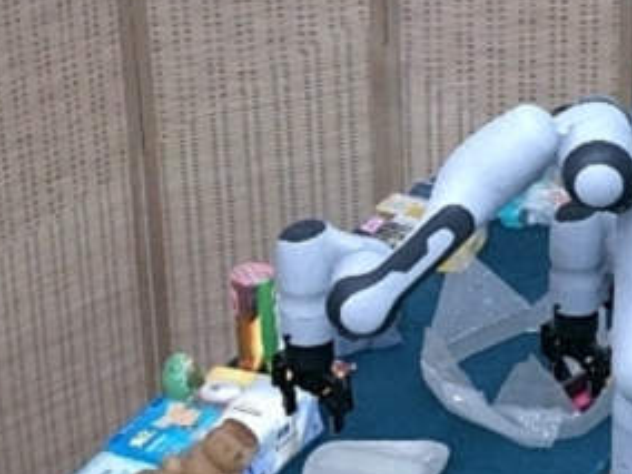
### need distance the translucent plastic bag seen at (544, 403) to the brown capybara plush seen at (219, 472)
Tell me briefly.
0.56 m

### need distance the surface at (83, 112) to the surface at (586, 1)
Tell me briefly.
1.01 m

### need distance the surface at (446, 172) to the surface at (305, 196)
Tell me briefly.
1.64 m

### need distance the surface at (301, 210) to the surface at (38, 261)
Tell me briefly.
0.58 m

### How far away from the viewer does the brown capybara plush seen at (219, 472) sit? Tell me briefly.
About 4.11 m.

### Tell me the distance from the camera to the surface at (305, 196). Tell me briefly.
It's roughly 5.42 m from the lens.

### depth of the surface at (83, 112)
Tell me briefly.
Approximately 5.13 m.

